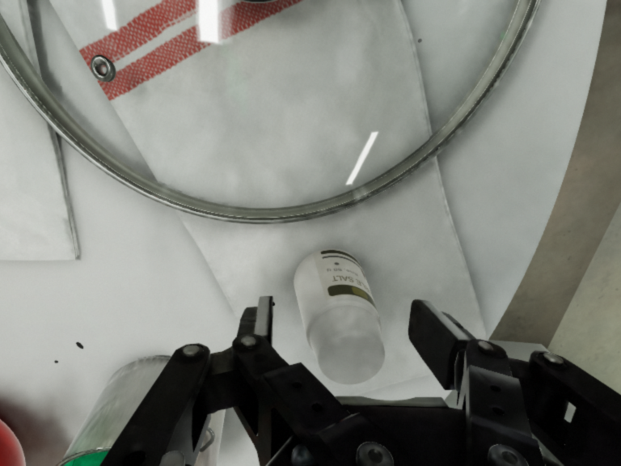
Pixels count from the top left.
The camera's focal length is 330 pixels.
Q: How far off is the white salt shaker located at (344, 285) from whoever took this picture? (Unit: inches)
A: Around 6 inches.
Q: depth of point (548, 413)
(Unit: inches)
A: Around 4 inches.
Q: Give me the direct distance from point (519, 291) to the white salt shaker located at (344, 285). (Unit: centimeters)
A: Around 116 centimeters.
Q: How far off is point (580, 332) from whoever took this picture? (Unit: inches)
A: Around 48 inches.
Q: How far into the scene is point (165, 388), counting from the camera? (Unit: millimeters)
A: Around 86 millimeters.
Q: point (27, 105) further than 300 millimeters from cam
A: No.
